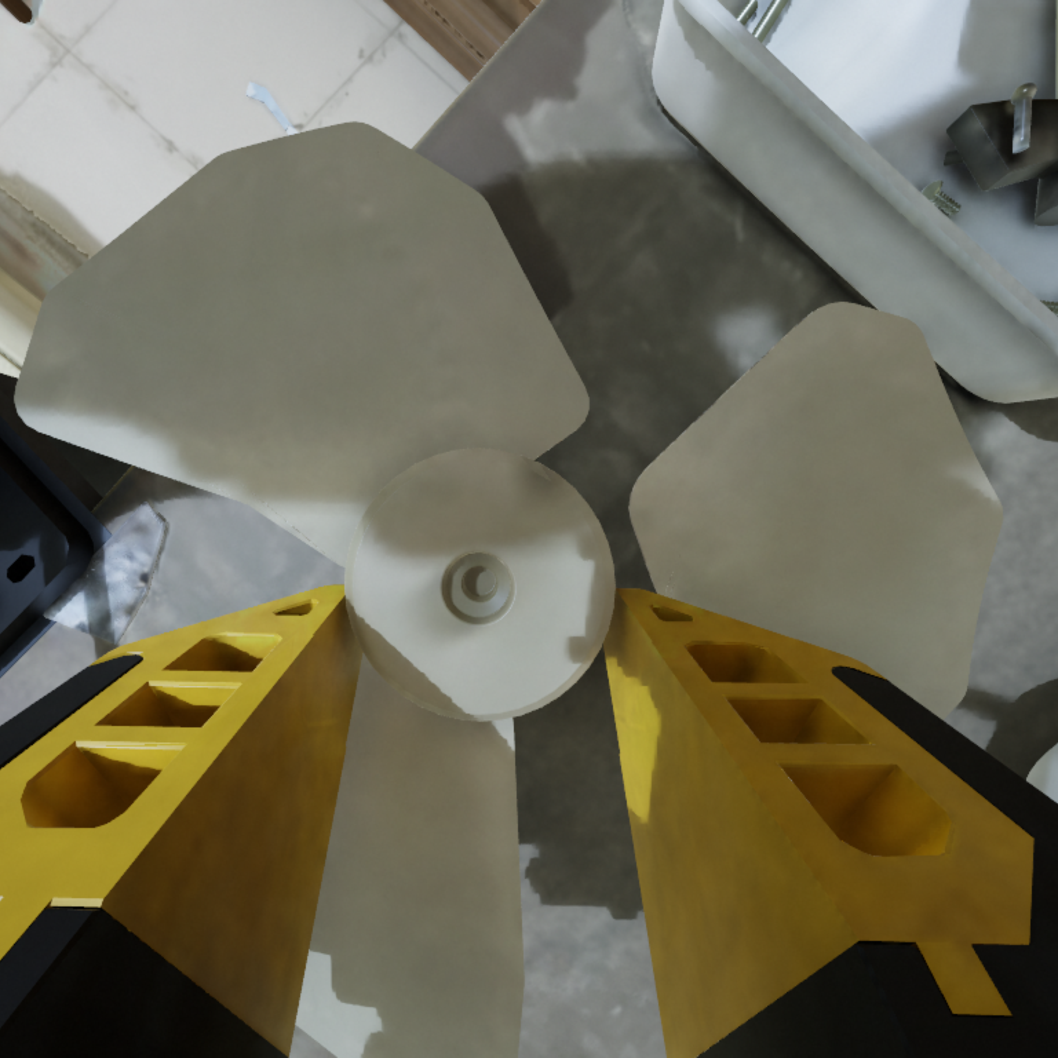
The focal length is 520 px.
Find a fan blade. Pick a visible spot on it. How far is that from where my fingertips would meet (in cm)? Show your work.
Where the fingertips would meet: pixel (480, 608), depth ~ 9.7 cm
Fan blade: pixel (362, 261), depth ~ 9.7 cm
Ahead = object depth - fingertip depth = 9.7 - 9.7 = 0.0 cm
Right of the fingertips ~ -2.2 cm
Down from the fingertips ~ -6.4 cm
Total distance = sqrt(ahead**2 + right**2 + down**2) = sqrt(0.0**2 + (-2.2)**2 + (-6.4)**2) = 6.8 cm
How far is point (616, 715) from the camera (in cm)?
9.2
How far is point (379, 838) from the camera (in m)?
0.10
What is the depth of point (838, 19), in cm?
15.9
